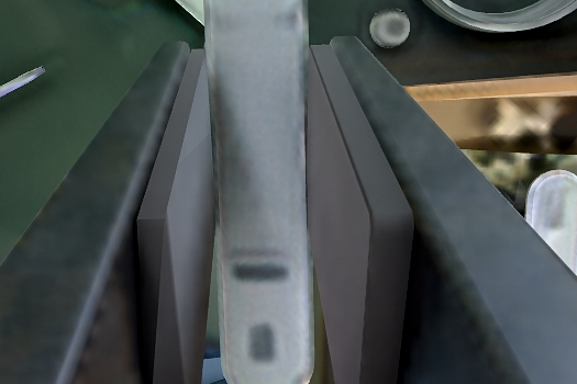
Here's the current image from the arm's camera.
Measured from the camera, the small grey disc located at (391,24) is 17 cm away.
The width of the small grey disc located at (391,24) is 1 cm.
